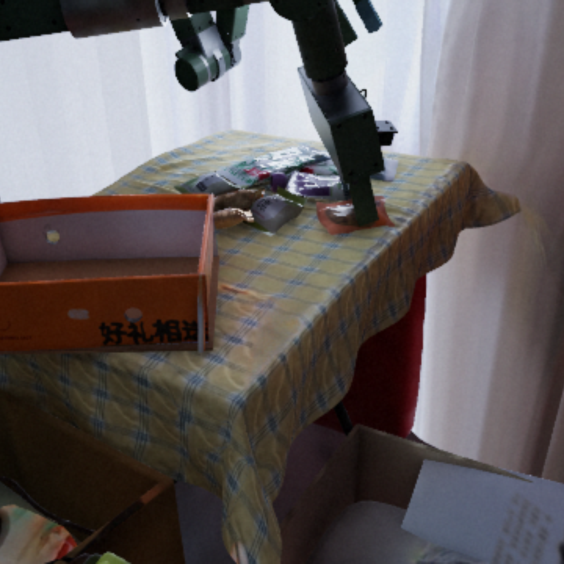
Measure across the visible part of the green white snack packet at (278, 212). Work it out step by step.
Real span ~ 4.9 cm
Opposite edges: (256, 200), (291, 219)
Span in pixels = sqrt((291 - 256)**2 + (219 - 200)**2) = 40 px
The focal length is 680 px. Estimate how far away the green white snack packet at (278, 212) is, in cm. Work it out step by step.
Distance from the camera = focal length * real span / span in pixels = 680 * 4.9 / 40 = 83.3 cm
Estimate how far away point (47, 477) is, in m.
0.712
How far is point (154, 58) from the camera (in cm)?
165.5
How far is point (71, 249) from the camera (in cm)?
76.9
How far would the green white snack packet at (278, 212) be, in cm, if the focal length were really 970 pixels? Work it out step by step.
Distance from the camera = focal length * real span / span in pixels = 970 * 4.9 / 40 = 118.8 cm
